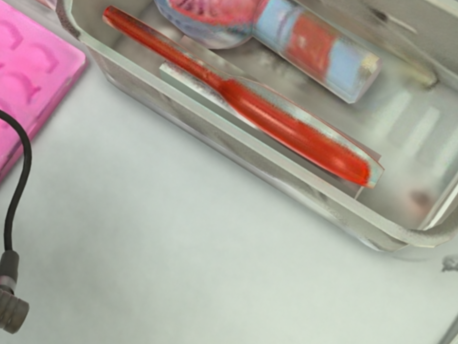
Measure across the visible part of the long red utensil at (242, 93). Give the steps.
Actual span: about 18.7 cm
Edge pixels: (107, 7), (378, 180)
Span in pixels = sqrt((378 - 107)^2 + (180 - 7)^2) = 322 px
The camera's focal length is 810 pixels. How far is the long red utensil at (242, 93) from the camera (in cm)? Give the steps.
Distance from the camera = focal length * actual span / span in pixels = 810 * 18.7 / 322 = 47.0 cm
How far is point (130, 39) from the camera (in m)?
0.534
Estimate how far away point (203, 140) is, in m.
0.502
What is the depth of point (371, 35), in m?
0.514
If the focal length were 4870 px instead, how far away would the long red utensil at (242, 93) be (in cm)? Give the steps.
Distance from the camera = focal length * actual span / span in pixels = 4870 * 18.7 / 322 = 282.8 cm
